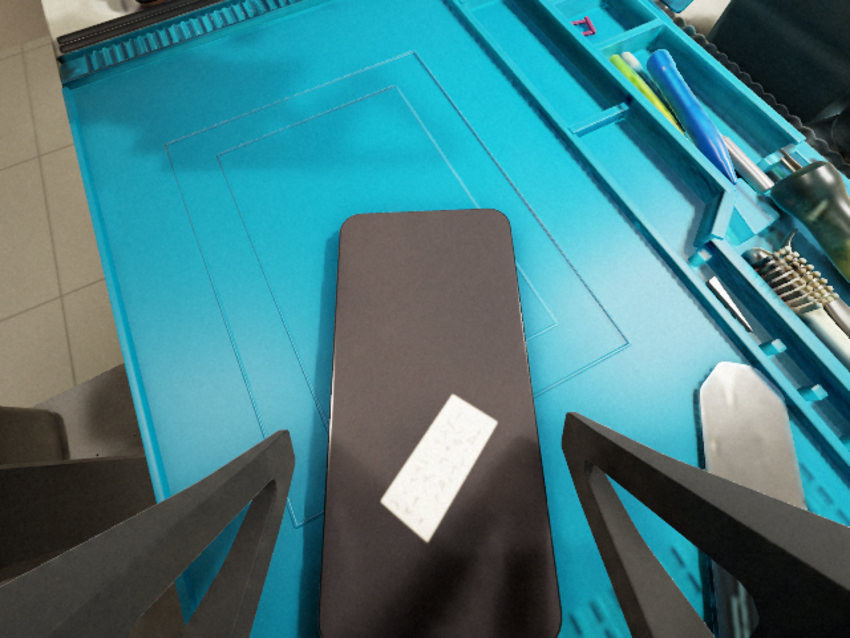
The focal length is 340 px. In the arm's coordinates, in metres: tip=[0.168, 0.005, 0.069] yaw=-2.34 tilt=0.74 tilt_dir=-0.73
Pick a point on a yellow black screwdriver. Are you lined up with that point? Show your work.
Yellow black screwdriver: at (820, 186)
Going straight down, the gripper lands at: (428, 436)
Offset right in the image ~ 0.161 m
Offset up in the image ~ 0.089 m
Image right, in the arm's axes = (cos(yaw), sin(yaw)) = (cos(-2.34), sin(-2.34)) = (-0.696, -0.718)
Image up, in the arm's axes = (-sin(yaw), cos(yaw)) = (0.718, -0.696)
Move = offset right * image right + offset up * image up = 0.161 * (-0.696, -0.718) + 0.089 * (0.718, -0.696) = (-0.048, -0.178) m
New position = tip + move = (0.168, 0.005) + (-0.048, -0.178) = (0.120, -0.173) m
Distance to move = sqrt((-0.048)**2 + (-0.178)**2) = 0.184 m
Lined up (within 0.02 m)? 0.184 >= 0.02, so no
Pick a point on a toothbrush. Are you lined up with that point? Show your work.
Toothbrush: at (797, 289)
Going straight down, the gripper lands at: (428, 436)
Offset right in the image ~ 0.149 m
Offset up in the image ~ 0.049 m
Image right, in the arm's axes = (cos(yaw), sin(yaw)) = (cos(-2.34), sin(-2.34)) = (-0.696, -0.718)
Image up, in the arm's axes = (-sin(yaw), cos(yaw)) = (0.718, -0.696)
Move = offset right * image right + offset up * image up = 0.149 * (-0.696, -0.718) + 0.049 * (0.718, -0.696) = (-0.069, -0.141) m
New position = tip + move = (0.168, 0.005) + (-0.069, -0.141) = (0.099, -0.136) m
Distance to move = sqrt((-0.069)**2 + (-0.141)**2) = 0.157 m
Lined up (within 0.02 m)? 0.157 >= 0.02, so no
